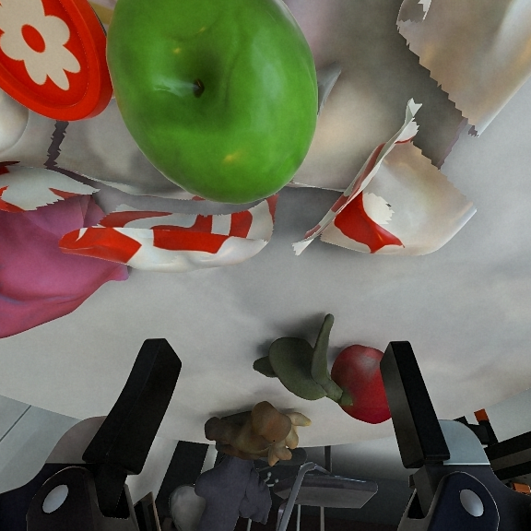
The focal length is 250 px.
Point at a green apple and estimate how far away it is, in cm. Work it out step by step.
Position in the image: (169, 78)
Edges: (116, 102), (318, 102)
Apparent size = 318 − 116 = 202 px
Real size ≈ 6.9 cm
Depth = focal length × real size / apparent size = 250 × 6.9 / 202 = 8.5 cm
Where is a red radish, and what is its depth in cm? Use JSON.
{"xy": [350, 369], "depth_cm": 25.5}
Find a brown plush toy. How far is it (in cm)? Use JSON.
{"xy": [238, 434], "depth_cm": 38.7}
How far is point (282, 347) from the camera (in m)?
0.267
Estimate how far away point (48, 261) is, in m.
0.171
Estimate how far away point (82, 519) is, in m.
0.056
